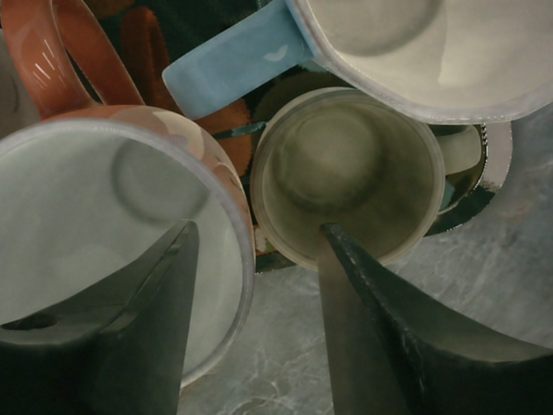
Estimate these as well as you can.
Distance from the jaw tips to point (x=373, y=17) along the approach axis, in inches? 3.8
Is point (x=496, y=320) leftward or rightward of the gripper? right
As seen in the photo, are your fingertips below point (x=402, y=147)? yes
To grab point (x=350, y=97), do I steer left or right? right
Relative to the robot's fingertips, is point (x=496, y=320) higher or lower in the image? lower
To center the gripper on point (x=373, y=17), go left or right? right
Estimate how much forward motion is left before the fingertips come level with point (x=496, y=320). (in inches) 0.9
